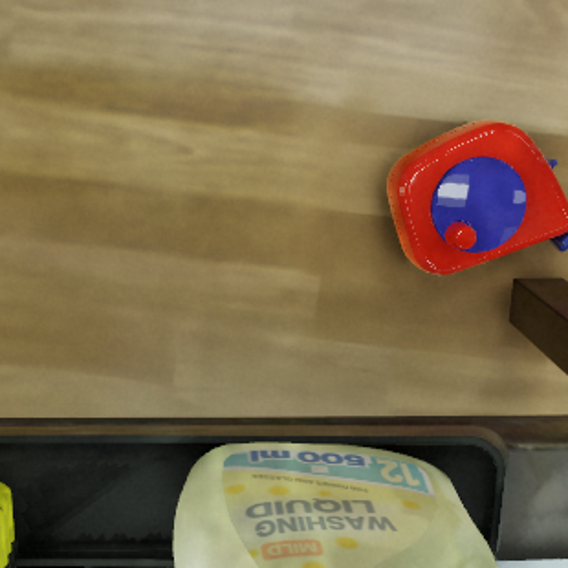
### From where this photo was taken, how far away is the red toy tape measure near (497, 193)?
40.7 centimetres

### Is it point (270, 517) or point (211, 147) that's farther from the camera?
point (211, 147)

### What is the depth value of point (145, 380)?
44.6 centimetres

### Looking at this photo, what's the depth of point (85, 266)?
43.1 centimetres

